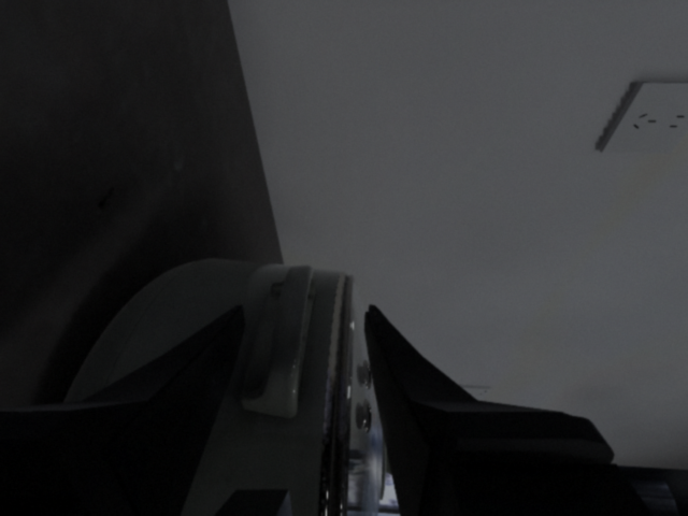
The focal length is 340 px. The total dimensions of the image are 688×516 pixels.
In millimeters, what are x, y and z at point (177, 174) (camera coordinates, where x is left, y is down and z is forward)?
(131, -66, 267)

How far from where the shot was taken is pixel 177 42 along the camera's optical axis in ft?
0.855

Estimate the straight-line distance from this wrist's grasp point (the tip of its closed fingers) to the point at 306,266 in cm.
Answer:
3.1

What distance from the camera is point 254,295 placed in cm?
18.7

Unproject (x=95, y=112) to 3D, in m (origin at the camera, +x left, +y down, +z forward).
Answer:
(0.135, -0.079, 0.183)

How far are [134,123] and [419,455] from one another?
9.54 inches

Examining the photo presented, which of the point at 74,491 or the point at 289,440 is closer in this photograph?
the point at 74,491

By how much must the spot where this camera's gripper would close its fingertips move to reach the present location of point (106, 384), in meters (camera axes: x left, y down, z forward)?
(0.088, 0.031, 0.010)

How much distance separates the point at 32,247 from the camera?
0.151 metres

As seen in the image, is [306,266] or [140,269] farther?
[140,269]

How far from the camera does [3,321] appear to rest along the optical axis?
13.9 cm

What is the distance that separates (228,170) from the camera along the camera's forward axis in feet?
1.202

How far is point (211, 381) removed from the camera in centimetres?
10.7

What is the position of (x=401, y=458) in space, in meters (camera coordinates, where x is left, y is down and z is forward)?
(-0.015, 0.053, 0.089)

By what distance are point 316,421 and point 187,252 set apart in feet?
0.660

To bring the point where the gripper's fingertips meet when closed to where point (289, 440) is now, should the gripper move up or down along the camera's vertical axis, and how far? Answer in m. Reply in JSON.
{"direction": "down", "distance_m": 0.051}

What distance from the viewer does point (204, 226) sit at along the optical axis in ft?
1.034

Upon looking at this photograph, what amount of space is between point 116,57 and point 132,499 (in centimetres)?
22.7

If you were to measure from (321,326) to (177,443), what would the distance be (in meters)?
0.088

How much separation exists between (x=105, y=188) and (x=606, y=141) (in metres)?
0.540

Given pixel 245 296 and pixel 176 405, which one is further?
pixel 245 296

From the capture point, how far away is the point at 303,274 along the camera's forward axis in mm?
150

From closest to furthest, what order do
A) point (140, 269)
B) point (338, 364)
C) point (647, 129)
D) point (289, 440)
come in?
point (289, 440) → point (338, 364) → point (140, 269) → point (647, 129)

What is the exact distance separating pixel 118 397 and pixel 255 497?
0.146 ft

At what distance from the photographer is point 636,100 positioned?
39.3cm

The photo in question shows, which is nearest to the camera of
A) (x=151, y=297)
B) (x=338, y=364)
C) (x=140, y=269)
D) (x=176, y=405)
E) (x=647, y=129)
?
(x=176, y=405)

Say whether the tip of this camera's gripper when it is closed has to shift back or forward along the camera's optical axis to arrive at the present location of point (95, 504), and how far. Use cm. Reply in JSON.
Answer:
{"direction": "back", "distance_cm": 7.1}
